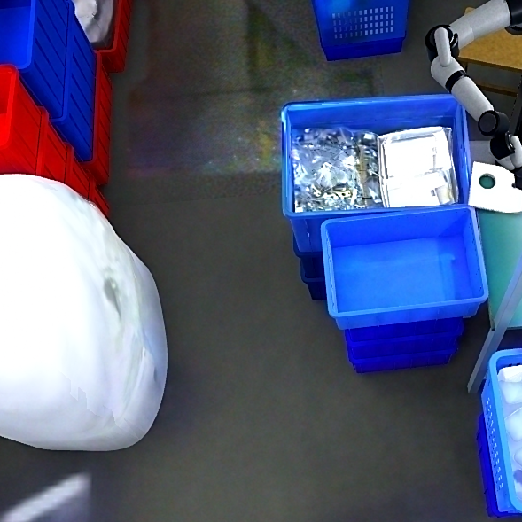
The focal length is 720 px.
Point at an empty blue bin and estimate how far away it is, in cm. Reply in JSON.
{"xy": [446, 243], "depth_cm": 243.1}
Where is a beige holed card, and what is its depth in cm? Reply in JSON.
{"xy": [501, 196], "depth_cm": 231.8}
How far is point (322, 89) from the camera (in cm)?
339.8
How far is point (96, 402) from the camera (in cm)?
240.2
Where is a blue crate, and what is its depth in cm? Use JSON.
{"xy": [401, 7], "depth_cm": 315.0}
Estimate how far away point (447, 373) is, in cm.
293.4
